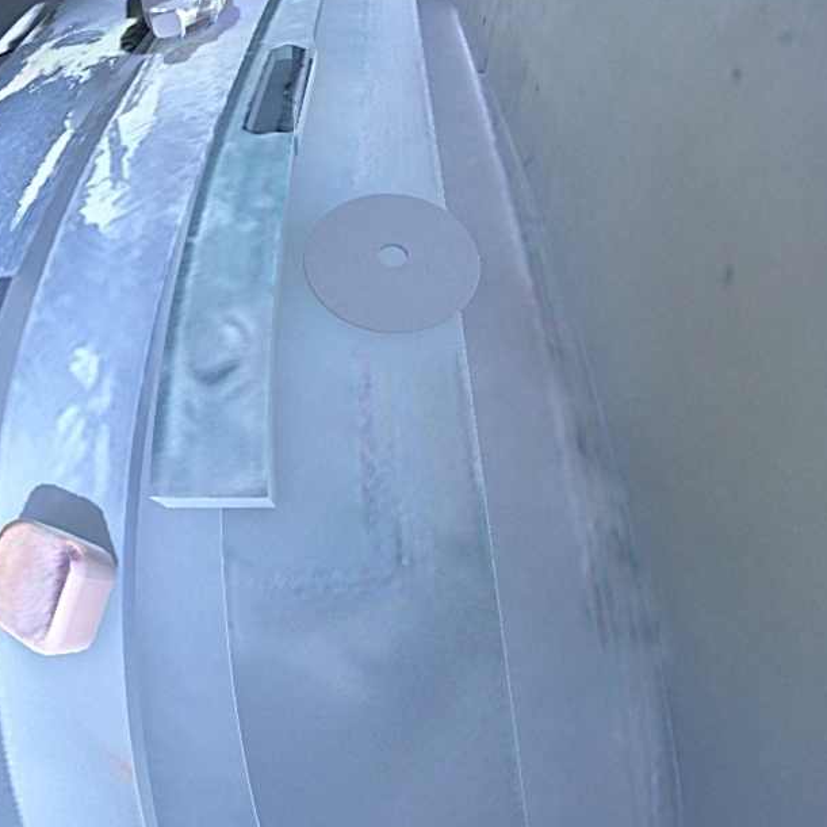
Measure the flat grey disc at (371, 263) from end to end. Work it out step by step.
Physical size ≈ 9.4 cm
Opposite edges: (303, 263), (479, 263)
Apparent size = 479 - 303 = 176 px
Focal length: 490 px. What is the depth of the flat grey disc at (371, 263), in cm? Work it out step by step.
Depth = focal length · physical size / apparent size = 490 · 9.4 / 176 = 26.2 cm
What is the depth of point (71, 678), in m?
0.132
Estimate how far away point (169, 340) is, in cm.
19.4
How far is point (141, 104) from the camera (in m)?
0.292
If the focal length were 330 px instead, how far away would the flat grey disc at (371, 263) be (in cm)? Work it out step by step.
Depth = focal length · physical size / apparent size = 330 · 9.4 / 176 = 17.6 cm
